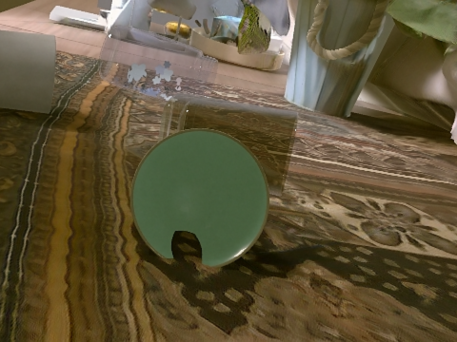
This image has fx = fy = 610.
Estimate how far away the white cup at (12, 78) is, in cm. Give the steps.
Physical size ≈ 6.7 cm
Edges: (9, 109), (17, 31)
Size in the image = √((17 − 9)² + (109 − 31)²) = 78 px
Depth = focal length × physical size ÷ size in the image = 610 × 6.7 ÷ 78 = 52.4 cm
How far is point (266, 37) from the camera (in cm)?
93.3
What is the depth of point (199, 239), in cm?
38.1
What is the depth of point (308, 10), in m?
0.822
